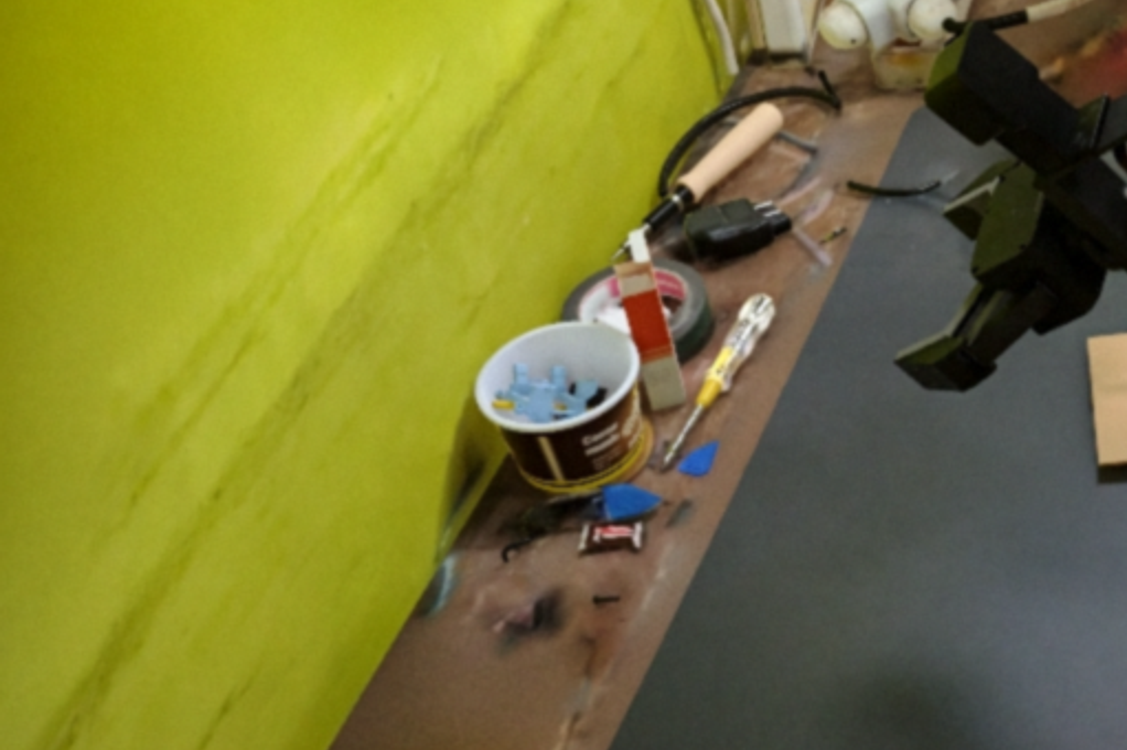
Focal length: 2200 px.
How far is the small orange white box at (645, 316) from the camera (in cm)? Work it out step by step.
Physical span ≈ 10.6 cm
Edge pixels: (630, 260), (669, 405)
Span in pixels = √((669 - 630)² + (405 - 260)²) = 150 px
Depth = focal length × physical span / span in pixels = 2200 × 10.6 / 150 = 155.5 cm
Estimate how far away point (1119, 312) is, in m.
1.509
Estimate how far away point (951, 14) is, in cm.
171.7
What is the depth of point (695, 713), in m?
1.308
